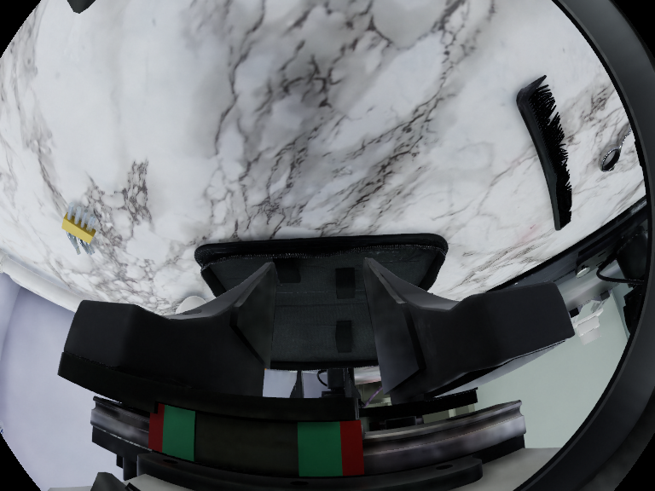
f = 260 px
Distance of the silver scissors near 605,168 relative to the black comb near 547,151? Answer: My estimate is 8.5 centimetres.
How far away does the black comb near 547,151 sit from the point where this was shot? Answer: Its depth is about 11.6 centimetres.
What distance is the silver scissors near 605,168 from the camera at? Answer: Approximately 11.5 centimetres.
